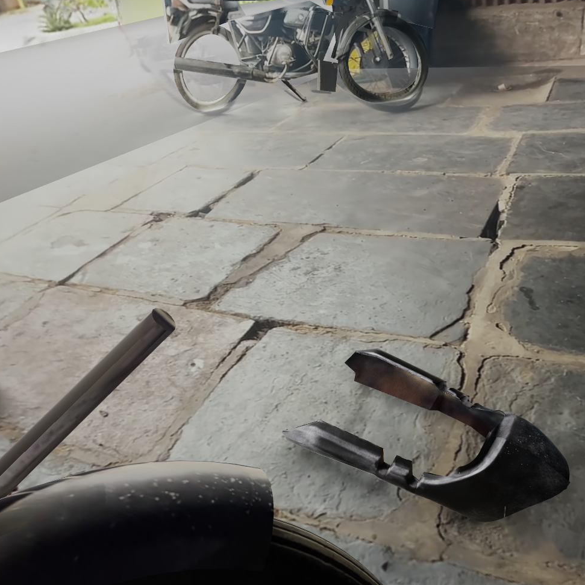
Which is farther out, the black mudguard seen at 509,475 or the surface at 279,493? My answer is the surface at 279,493.
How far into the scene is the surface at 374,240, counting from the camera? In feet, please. 7.3 ft or so.
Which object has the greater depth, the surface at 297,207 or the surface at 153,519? It would be the surface at 297,207.
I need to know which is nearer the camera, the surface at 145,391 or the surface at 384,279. The surface at 145,391 sits closer.
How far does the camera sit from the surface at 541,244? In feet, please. Its depth is about 6.6 ft.
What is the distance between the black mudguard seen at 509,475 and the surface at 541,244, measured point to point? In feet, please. My estimate is 3.8 ft.
